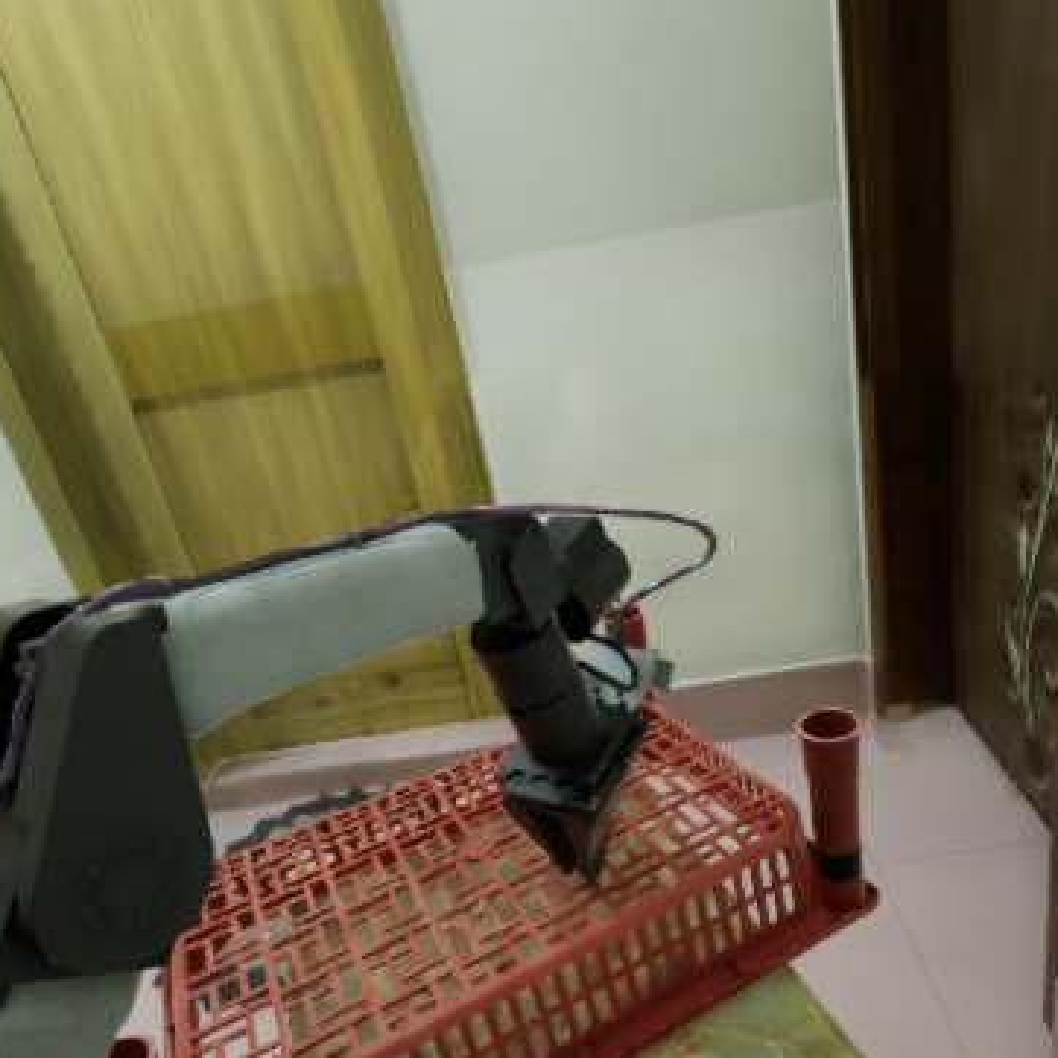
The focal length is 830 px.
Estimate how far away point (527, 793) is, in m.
0.560
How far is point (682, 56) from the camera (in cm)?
138.9
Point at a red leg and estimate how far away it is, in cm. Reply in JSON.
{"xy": [840, 732], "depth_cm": 61.7}
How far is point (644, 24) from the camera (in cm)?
137.1
